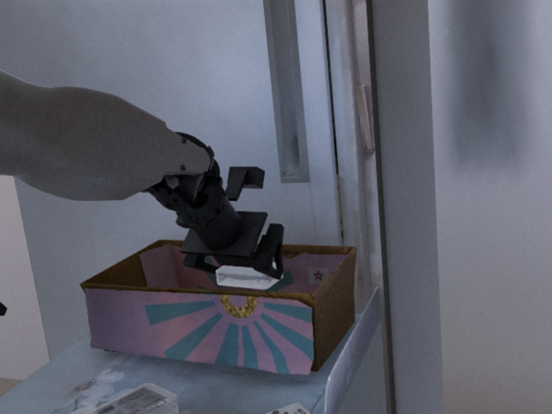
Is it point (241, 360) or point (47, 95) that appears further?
point (241, 360)

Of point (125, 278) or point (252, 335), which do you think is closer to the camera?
point (252, 335)

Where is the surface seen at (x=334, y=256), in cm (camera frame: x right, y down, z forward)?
(7.9, 6.7, 88.1)

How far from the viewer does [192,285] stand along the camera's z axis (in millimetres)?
998

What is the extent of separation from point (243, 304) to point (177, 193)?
0.155 meters

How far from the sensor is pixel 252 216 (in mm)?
812

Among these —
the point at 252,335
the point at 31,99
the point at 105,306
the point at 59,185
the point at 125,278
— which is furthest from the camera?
the point at 125,278

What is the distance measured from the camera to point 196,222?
2.423ft

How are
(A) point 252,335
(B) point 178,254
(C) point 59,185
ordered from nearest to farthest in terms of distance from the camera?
(C) point 59,185, (A) point 252,335, (B) point 178,254

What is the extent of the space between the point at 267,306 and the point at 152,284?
28.7 cm

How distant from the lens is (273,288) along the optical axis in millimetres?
933

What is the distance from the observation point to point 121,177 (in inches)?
24.89

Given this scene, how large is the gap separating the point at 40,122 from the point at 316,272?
441 mm

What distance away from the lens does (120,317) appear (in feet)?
2.754

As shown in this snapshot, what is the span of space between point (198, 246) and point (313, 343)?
187mm

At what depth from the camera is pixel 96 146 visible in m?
0.620

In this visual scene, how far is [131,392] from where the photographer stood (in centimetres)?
72.2

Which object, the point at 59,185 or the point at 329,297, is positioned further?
the point at 329,297

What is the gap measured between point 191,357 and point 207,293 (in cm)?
8.8

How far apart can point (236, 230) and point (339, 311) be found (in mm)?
170

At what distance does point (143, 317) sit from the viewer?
82.4 cm

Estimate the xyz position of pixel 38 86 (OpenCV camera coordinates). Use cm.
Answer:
(-22.1, -11.2, 61.0)

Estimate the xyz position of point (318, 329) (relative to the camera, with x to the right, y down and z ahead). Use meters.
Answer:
(0.050, 0.144, 0.762)
